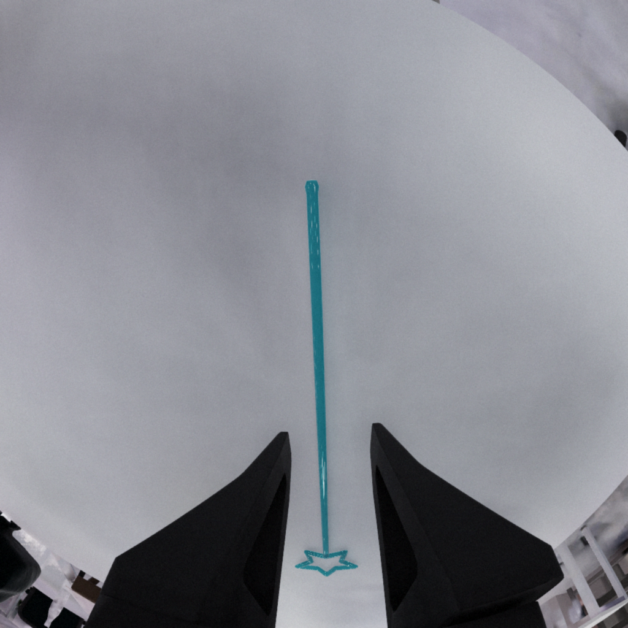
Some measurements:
Estimate the distance between the camera and the spot at (404, 542). Reply in plain English.
=> The camera is 2.9 in from the spot at (404, 542).
So how much further back is the spot at (402, 574) than the spot at (495, 544), then? Reply in plain English.
=> 1.2 in behind.
checking depth order, the teal star-topped stick at pixel (314, 186) or the spot at (427, 536) nearer the camera? Reply in plain English.
=> The spot at (427, 536).
Depth of the spot at (193, 603) from the viewer? Reply in plain English.
=> The depth is 1.2 in.
